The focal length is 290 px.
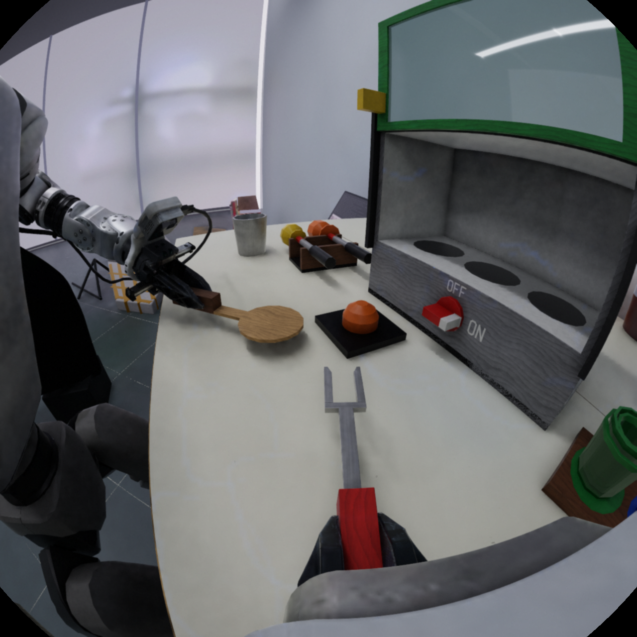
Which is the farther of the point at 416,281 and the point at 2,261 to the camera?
the point at 416,281

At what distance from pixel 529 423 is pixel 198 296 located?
1.189 ft

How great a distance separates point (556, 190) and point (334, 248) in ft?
1.15

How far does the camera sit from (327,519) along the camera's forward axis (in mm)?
144

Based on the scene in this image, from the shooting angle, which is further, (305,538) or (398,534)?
(305,538)

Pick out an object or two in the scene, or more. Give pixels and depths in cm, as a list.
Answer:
- large beaker (602,462): 10.8 cm
- orange faceted dome (362,319): 29.5 cm
- fork (354,509): 10.2 cm
- paddle (282,317): 30.1 cm
- gray tapered container (256,228): 51.6 cm
- slab (386,336): 29.9 cm

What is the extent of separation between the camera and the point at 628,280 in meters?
0.10

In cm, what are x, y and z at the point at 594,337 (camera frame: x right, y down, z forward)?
(20.0, 1.4, 13.9)

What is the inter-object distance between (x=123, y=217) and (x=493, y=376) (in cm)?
48.6

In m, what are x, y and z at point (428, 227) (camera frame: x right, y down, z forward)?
(0.165, -0.136, 0.393)

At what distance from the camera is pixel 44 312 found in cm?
73.6

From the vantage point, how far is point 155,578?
17.4 centimetres

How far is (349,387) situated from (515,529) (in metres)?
0.18

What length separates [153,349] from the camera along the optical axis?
1479 mm

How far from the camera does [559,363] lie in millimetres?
170

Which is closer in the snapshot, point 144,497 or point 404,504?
point 404,504

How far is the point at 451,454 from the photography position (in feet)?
0.59

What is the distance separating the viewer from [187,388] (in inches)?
9.35
